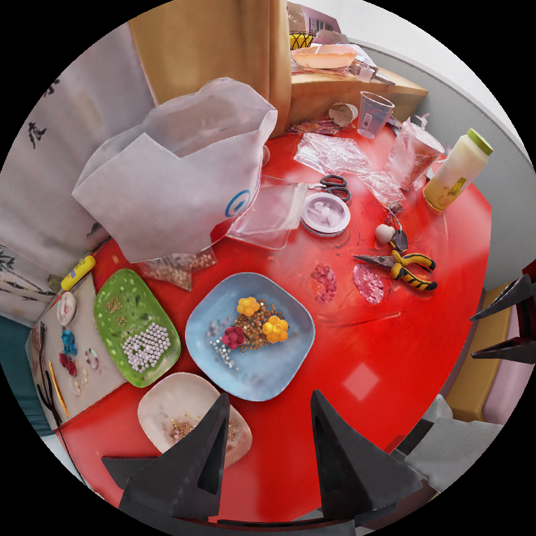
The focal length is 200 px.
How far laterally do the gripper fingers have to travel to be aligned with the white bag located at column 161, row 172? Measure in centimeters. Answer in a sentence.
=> The lateral offset of the white bag located at column 161, row 172 from the gripper fingertips is 11.5cm left.
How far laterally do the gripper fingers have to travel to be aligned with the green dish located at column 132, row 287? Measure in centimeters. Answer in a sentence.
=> The lateral offset of the green dish located at column 132, row 287 from the gripper fingertips is 21.1cm left.
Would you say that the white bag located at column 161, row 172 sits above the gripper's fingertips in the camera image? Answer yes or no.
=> Yes.
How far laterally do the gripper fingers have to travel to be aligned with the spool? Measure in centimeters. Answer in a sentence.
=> The lateral offset of the spool from the gripper fingertips is 10.0cm right.
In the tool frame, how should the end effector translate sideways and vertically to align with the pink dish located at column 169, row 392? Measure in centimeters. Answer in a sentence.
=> The alignment correction needed for the pink dish located at column 169, row 392 in gripper coordinates is 12.9cm left and 11.3cm down.
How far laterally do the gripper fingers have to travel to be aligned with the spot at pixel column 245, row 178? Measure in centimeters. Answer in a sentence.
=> The lateral offset of the spot at pixel column 245, row 178 from the gripper fingertips is 2.5cm left.
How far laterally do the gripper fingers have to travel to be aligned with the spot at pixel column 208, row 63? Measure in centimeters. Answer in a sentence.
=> The lateral offset of the spot at pixel column 208, row 63 from the gripper fingertips is 8.2cm left.
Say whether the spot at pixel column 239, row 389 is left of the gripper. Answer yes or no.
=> yes
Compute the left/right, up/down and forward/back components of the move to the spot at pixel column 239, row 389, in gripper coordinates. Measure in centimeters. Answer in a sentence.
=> The fingertips will meet the spot at pixel column 239, row 389 after a gripper-frame move of 3.4cm left, 9.0cm down and 7.0cm forward.
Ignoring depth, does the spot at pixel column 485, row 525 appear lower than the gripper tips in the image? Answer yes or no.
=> Yes.
